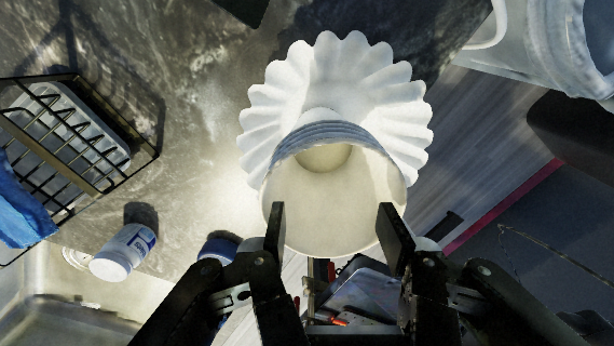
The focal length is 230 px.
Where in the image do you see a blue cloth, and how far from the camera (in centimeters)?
(21, 228), 24.0 centimeters

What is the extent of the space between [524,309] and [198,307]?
10.7cm

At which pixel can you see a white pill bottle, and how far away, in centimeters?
(136, 238), 30.9 centimeters

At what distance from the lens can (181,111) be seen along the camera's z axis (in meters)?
0.258

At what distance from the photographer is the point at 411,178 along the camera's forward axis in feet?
0.761

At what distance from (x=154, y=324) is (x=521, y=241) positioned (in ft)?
6.713

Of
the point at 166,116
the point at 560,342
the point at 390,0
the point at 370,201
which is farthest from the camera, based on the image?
the point at 166,116

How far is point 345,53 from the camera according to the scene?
0.199 metres

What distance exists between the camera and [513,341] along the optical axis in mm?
72

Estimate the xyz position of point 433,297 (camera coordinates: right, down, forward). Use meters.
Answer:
(0.043, 0.043, 0.077)

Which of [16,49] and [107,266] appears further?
[107,266]

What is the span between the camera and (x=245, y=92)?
248mm

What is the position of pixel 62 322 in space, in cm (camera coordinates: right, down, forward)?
(-70.3, 42.9, 64.4)

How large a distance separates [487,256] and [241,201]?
6.120 feet

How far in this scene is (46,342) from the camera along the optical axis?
1.972 ft

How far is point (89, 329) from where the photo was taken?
662mm

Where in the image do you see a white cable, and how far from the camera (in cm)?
[500,34], 23.0 cm

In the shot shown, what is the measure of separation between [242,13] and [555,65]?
92.3cm

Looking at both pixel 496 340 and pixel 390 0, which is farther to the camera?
pixel 390 0

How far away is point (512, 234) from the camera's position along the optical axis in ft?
4.709
